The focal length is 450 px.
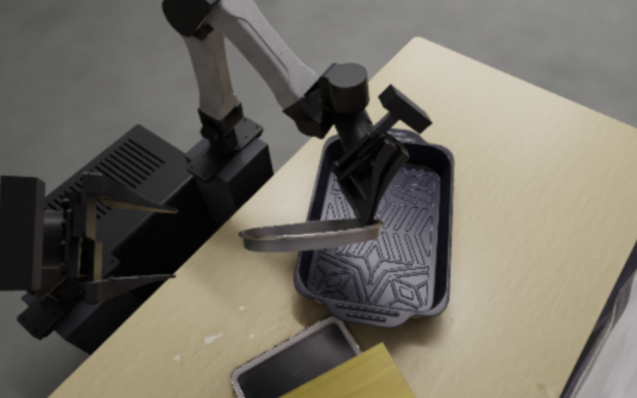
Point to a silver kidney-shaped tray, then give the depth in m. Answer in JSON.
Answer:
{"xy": [341, 233], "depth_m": 0.533}

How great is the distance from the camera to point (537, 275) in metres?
0.86

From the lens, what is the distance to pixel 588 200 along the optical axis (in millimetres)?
952

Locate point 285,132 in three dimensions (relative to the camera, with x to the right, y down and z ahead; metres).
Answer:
(-0.150, -0.304, 2.103)

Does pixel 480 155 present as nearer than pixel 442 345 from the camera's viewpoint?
No

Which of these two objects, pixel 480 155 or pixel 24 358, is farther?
pixel 24 358

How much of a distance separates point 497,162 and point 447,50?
1.283 feet

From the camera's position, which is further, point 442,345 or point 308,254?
point 308,254

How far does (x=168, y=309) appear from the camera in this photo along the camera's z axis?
33.23 inches

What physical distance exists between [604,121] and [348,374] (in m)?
0.90

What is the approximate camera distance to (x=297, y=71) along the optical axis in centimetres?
73.0

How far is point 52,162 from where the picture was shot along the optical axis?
205.0 cm

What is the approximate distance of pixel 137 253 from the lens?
3.613 feet

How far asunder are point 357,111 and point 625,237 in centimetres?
63.2

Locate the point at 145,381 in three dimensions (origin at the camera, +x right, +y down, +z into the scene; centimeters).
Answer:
(-30.3, 32.1, 76.8)

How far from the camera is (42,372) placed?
1507 millimetres

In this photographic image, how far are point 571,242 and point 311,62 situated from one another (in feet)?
5.78

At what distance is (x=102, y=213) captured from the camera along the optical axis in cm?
108.6
